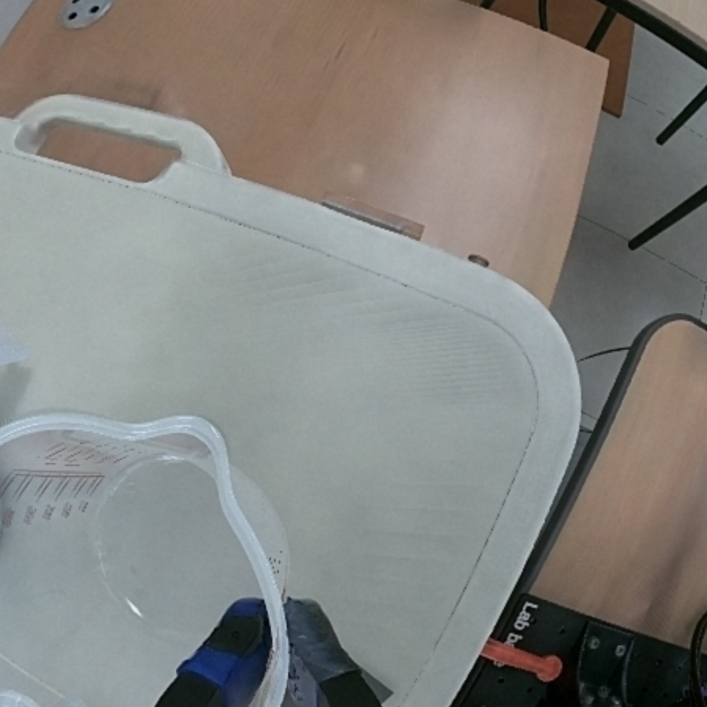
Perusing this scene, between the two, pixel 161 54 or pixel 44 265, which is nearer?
pixel 44 265

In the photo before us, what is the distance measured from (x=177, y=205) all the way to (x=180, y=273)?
0.033 metres

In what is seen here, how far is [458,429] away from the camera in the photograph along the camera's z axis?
21.6cm

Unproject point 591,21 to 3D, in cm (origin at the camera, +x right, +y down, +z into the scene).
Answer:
(74.0, -100.2, 129.7)

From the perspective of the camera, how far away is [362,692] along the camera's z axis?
8.0cm

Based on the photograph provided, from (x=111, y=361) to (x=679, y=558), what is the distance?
488 millimetres

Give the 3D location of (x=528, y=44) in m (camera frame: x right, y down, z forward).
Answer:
(0.192, -0.327, 0.484)

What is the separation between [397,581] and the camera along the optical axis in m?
0.208

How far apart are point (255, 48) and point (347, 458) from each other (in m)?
0.461

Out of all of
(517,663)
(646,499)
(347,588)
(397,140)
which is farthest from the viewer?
(397,140)

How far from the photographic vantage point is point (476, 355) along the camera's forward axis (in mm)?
220

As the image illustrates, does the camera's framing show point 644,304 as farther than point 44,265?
Yes

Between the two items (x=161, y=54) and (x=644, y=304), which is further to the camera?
(x=644, y=304)

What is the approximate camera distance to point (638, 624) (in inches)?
15.67

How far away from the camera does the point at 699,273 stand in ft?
3.982

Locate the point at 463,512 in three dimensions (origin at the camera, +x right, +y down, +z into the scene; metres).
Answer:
(0.047, 0.065, 0.211)

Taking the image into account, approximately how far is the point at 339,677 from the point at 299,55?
0.541m

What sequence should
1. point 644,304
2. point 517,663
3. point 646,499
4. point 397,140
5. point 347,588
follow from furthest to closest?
point 644,304
point 397,140
point 646,499
point 517,663
point 347,588

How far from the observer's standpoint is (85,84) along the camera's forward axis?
485 mm

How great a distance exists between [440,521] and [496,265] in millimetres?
296

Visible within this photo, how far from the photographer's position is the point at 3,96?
488 mm

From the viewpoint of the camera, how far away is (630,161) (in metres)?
1.254

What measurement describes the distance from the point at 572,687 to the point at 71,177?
1.642 ft
